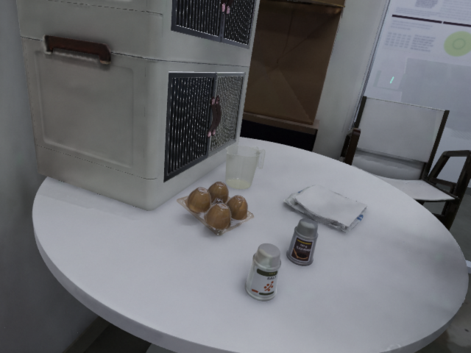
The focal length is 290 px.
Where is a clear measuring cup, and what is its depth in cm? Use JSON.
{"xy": [235, 170], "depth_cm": 67.0}
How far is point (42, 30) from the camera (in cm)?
50.7
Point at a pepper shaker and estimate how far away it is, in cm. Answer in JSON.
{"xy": [303, 229], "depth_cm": 45.1}
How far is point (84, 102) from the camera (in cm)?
52.7
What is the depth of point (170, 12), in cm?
45.1
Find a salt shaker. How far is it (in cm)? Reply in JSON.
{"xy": [262, 282], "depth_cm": 37.7}
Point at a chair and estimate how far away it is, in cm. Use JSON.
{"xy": [371, 125], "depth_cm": 170.5}
